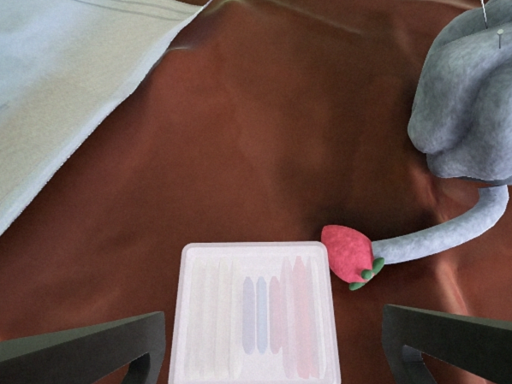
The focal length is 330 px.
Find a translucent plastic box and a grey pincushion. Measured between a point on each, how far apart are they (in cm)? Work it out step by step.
Translucent plastic box: pixel (256, 292), depth ≈ 11.4 cm
Grey pincushion: pixel (478, 98), depth ≈ 12.6 cm
Difference across the image ≈ 11.1 cm
Depth difference = 12.6 - 11.4 = 1.2 cm
Total distance = sqrt(difference across the image^2 + depth difference^2) = sqrt(11.1^2 + 1.2^2) = 11.2 cm
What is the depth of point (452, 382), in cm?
12.0
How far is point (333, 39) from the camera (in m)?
0.227
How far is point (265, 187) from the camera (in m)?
0.174
